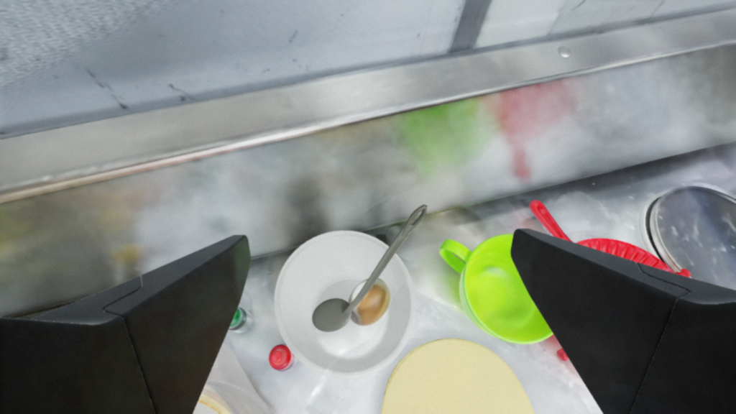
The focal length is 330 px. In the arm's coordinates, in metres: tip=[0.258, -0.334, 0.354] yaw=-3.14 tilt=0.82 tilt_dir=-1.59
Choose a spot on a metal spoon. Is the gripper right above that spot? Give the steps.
Metal spoon: pixel (324, 317)
Where the gripper would land: (359, 329)
Error right in the picture ≈ -0.038 m
Error up in the picture ≈ 0.013 m
Picture right, in the arm's axes = (cos(yaw), sin(yaw)) = (cos(-3.14), sin(-3.14)) = (-1.000, -0.002)
Picture up, in the arm's axes = (-sin(yaw), cos(yaw)) = (0.002, -1.000)
Move = error right * picture right + error up * picture up = -0.038 * (-1.000, -0.002) + 0.013 * (0.002, -1.000) = (0.038, -0.013) m
Target = tip + move = (0.258, -0.334) + (0.038, -0.013) = (0.296, -0.347) m
Length of the move = sqrt(0.038^2 + (-0.013)^2) = 0.040 m
Lined up (within 0.02 m)? 0.040 >= 0.02, so no
